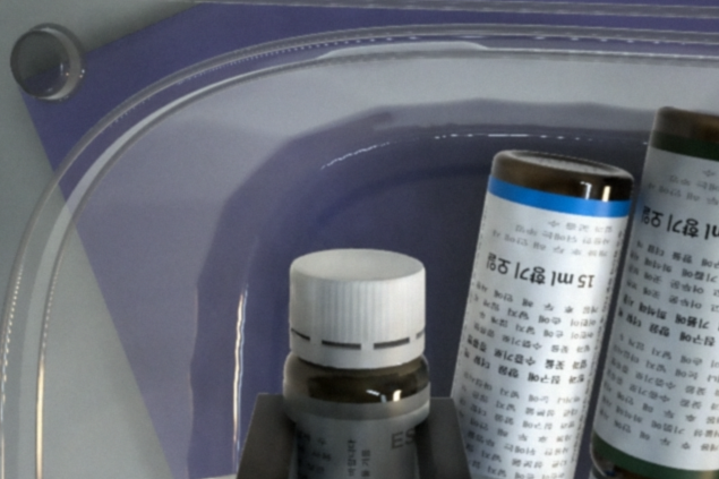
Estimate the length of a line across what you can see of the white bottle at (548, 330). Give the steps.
True size ~ 2.3 cm
Edge pixels: (465, 313), (601, 342)
Size in the image = sqrt((601 - 465)**2 + (342 - 313)**2) = 139 px
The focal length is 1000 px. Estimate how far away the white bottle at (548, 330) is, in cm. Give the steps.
Depth = focal length * true size / size in the image = 1000 * 2.3 / 139 = 16.5 cm
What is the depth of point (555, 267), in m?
0.16
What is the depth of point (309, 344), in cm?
15.4
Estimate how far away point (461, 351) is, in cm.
17.4
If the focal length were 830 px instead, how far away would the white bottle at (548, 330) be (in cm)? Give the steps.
Depth = focal length * true size / size in the image = 830 * 2.3 / 139 = 13.7 cm
